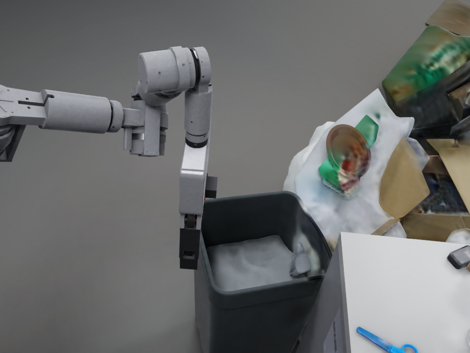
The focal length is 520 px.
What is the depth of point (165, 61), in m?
0.81
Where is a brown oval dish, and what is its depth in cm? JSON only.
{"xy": [352, 145], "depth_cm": 187.2}
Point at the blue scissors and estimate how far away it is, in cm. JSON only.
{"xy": [367, 335], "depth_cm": 104.7}
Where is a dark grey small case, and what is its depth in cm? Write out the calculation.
Position in the image: (458, 259)
Opposite edges: (457, 249), (464, 266)
Apparent size = √((464 - 457)² + (266 - 249)²) = 18 px
Real size ≈ 4.3 cm
Distance = focal length · real size / apparent size = 520 · 4.3 / 18 = 124.2 cm
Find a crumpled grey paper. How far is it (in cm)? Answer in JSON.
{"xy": [296, 269], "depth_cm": 155.0}
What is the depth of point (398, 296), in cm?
112.9
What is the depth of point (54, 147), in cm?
256.4
